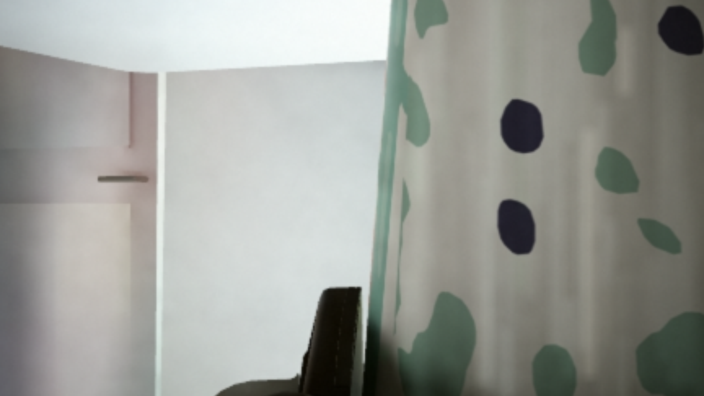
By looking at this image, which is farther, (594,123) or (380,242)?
(380,242)

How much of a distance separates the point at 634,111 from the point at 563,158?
0.033 ft

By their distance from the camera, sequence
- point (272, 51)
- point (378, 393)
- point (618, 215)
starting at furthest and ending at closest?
point (272, 51) → point (378, 393) → point (618, 215)

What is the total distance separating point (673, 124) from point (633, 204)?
0.011 meters

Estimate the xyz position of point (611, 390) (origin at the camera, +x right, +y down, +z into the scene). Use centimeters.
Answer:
(3.0, 2.2, 11.4)

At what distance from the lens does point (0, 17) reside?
1469mm

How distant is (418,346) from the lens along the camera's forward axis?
0.423 feet

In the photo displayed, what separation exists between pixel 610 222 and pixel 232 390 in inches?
2.11

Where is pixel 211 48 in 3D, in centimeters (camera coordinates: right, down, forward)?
(-25.0, -26.6, 175.2)

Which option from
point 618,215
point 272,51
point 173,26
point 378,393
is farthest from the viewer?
point 272,51

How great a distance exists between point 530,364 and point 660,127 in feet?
0.105

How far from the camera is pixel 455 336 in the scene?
12.4cm

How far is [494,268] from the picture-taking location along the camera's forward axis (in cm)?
12.1

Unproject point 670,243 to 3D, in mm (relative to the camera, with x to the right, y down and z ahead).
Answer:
(37, 5, 114)

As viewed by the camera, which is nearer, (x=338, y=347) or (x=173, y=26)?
(x=338, y=347)

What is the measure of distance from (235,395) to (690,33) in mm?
73

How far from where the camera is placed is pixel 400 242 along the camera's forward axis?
13.5cm

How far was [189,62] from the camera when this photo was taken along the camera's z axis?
1.942 m

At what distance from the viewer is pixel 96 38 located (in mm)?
1655

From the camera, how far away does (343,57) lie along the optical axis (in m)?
1.870

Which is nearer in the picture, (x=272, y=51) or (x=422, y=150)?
(x=422, y=150)

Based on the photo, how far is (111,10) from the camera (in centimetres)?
141.2
